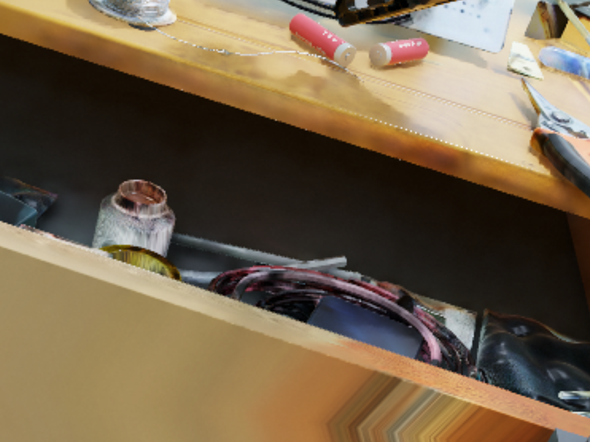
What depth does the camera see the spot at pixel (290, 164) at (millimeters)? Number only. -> 823
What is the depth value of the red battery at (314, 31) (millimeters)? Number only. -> 652
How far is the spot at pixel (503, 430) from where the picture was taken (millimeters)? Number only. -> 450
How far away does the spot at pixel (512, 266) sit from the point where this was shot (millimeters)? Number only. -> 782
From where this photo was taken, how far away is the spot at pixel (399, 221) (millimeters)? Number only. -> 792
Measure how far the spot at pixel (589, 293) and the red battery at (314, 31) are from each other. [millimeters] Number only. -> 298
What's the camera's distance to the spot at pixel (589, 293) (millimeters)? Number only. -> 770
